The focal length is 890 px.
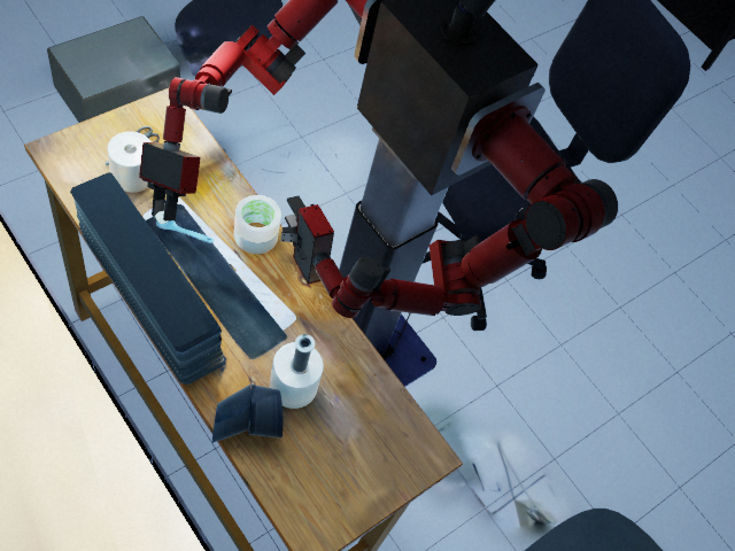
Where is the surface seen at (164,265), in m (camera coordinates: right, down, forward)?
(-0.426, -0.021, 1.866)

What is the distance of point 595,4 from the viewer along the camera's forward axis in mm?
2537

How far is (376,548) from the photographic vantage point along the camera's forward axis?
2.487 metres

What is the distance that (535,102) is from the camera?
1779 millimetres

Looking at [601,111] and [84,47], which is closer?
[601,111]

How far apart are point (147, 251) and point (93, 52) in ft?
5.177

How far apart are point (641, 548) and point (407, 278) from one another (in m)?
1.099

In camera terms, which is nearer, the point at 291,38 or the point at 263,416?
the point at 263,416

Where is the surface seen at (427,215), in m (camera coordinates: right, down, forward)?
(0.150, -0.150, 2.207)

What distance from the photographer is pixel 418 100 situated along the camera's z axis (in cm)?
180.9

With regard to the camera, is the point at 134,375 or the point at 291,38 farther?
the point at 134,375

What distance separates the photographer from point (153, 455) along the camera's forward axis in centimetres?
256.2

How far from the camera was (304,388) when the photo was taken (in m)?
1.844

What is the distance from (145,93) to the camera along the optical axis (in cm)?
321.2

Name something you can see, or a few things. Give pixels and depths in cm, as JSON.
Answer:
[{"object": "light blue brush", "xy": [180, 230], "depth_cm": 202.1}, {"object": "white printed sheet", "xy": [268, 299], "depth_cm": 204.9}, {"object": "chair", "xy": [636, 80], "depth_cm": 247.2}]

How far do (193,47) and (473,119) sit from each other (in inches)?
78.47

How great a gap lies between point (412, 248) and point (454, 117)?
0.617 metres

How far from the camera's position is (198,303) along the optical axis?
183.3cm
